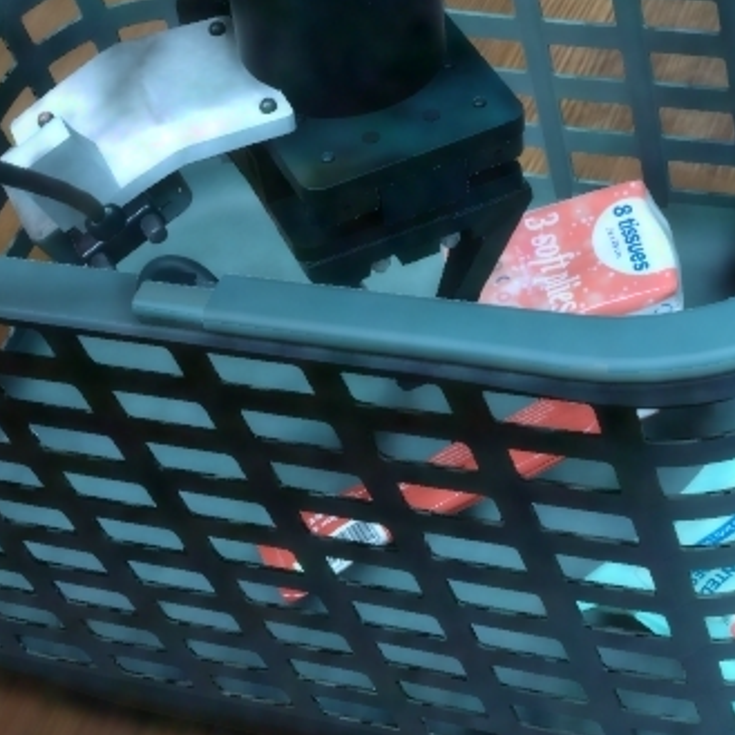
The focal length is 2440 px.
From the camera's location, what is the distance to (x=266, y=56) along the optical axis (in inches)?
25.73

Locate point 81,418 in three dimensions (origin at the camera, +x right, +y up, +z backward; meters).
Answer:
(-0.073, -0.013, -0.626)

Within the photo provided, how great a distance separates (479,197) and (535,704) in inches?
5.55

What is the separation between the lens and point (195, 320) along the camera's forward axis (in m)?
0.530

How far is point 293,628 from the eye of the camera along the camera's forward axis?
0.792 metres

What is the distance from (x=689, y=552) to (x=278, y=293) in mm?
122

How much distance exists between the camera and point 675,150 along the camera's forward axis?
2.736 feet

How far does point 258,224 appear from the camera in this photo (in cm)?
92.6

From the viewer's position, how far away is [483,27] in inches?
32.76

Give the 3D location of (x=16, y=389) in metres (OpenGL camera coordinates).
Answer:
(-0.127, -0.008, -0.890)

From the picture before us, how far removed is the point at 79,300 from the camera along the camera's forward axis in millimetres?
551

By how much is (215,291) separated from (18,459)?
0.491 feet

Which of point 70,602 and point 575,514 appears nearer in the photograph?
point 70,602

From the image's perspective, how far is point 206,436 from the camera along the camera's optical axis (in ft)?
1.997

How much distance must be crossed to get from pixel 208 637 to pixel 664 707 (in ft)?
0.458

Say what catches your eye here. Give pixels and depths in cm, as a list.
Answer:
- grey plastic basket [61, 543]: 69.8 cm
